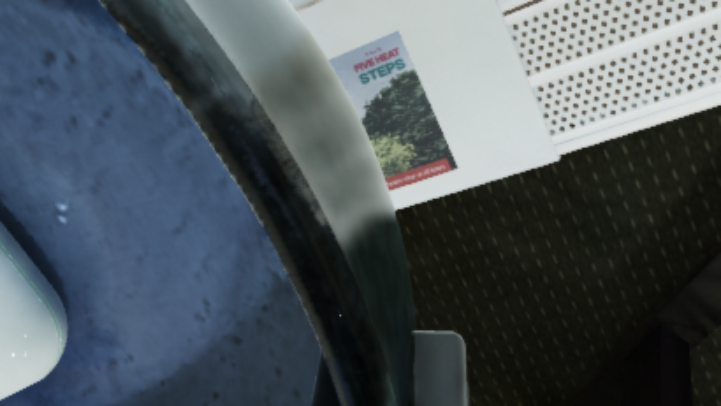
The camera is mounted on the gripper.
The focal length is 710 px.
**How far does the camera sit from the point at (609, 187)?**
0.962 m, roughly.

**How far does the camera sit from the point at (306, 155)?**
0.068 m, roughly.

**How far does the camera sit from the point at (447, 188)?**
0.370 m, roughly.

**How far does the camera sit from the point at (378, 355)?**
0.069 m, roughly.

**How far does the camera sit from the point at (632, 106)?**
0.327 m, roughly.

